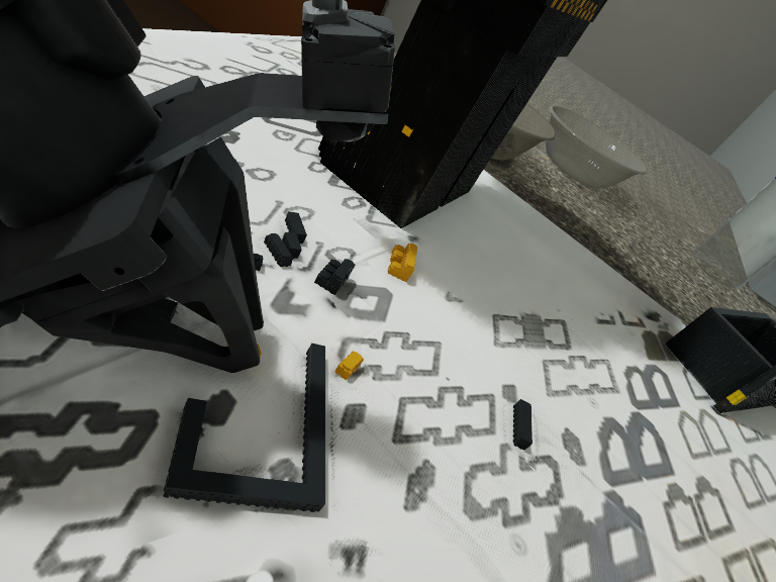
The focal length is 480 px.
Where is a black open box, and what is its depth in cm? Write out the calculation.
Location: (749, 370)
Edge pixels: (720, 308), (720, 413)
Size in the image = 413 - 308 = 105 px
Actual size: about 8.9 cm
Distance = focal length * actual size / size in the image = 480 * 8.9 / 105 = 40.7 cm
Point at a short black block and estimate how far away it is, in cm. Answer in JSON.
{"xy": [337, 271], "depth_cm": 28.1}
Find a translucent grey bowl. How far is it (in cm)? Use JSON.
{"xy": [584, 150], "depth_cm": 65.6}
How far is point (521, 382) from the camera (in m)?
0.308
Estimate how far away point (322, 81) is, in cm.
13.3
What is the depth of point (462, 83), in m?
0.312
